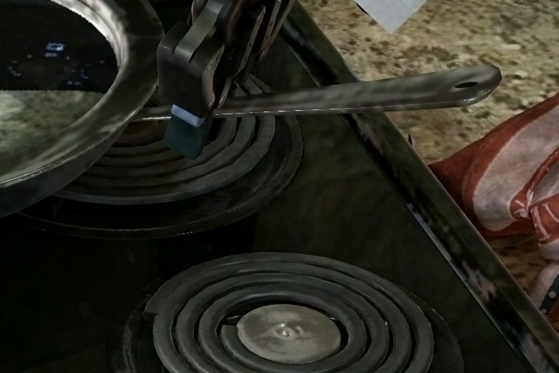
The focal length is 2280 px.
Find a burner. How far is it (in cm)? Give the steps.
Position in the image: (305, 351)
Edge pixels: (143, 312), (422, 312)
Apparent span = 422 − 143 = 279 px
Real span ≈ 14.9 cm
Depth = focal length × real span ÷ apparent span = 2280 × 14.9 ÷ 279 = 121.8 cm
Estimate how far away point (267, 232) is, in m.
1.293
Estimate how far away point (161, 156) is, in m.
1.327
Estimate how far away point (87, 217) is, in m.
1.340
